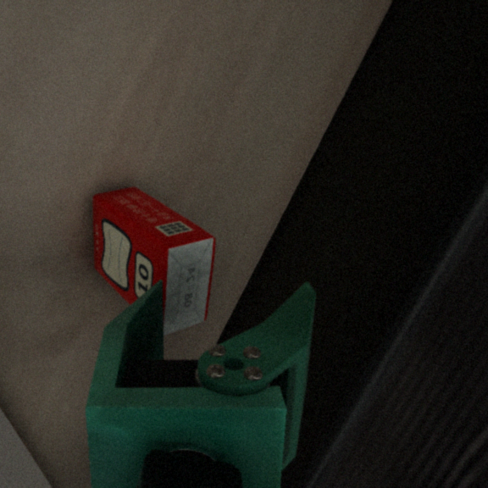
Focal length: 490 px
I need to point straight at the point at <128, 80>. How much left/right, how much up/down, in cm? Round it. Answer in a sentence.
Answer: Correction is 3 centimetres to the left and 9 centimetres up.
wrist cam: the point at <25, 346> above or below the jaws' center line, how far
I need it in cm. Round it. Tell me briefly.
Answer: A correction of 6 centimetres down.
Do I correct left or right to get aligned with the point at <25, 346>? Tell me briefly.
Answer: From what I can see, left.
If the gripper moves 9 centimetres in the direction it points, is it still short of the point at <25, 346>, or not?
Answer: no
